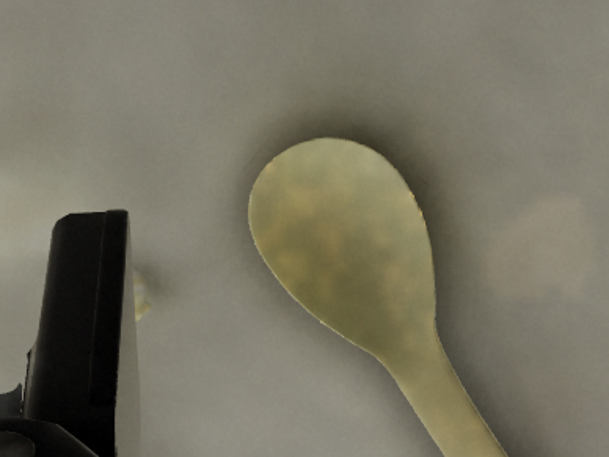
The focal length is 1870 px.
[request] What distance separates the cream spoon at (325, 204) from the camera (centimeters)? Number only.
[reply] 40.2
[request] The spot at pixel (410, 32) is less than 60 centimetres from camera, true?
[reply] Yes
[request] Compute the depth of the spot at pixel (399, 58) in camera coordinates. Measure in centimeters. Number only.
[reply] 39.8
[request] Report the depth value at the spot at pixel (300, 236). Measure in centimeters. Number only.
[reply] 40.3
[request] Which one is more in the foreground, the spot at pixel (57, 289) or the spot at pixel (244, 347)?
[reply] spot at pixel (57, 289)
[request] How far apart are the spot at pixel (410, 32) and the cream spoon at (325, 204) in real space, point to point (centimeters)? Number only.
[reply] 4.1
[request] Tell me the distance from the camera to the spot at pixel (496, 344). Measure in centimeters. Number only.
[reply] 41.1
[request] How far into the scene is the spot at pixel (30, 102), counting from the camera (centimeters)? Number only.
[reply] 40.6
